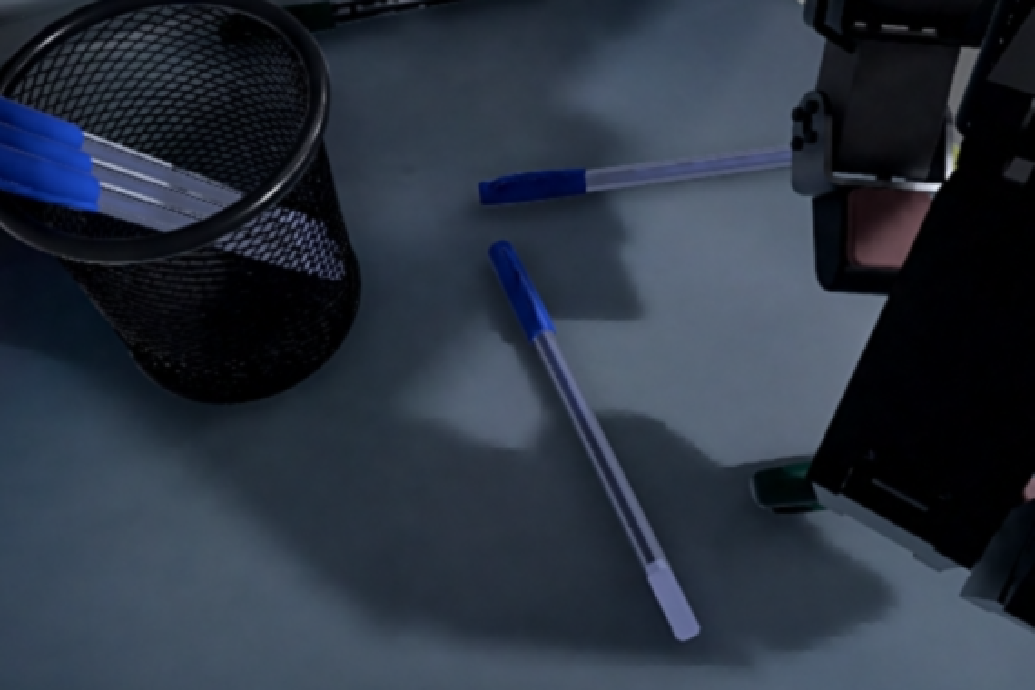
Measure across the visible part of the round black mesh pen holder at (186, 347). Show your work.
True size ≈ 12.8 cm
Opposite edges: (51, 22), (349, 330)
Size in pixels = sqrt((349 - 51)^2 + (330 - 22)^2) = 429 px
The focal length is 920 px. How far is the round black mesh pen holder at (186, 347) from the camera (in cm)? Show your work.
Depth = focal length * true size / size in pixels = 920 * 12.8 / 429 = 27.4 cm
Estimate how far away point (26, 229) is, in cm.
22.0
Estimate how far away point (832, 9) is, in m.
0.236
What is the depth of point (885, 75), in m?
0.237
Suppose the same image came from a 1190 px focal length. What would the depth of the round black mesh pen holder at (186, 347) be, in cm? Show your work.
Depth = focal length * true size / size in pixels = 1190 * 12.8 / 429 = 35.5 cm
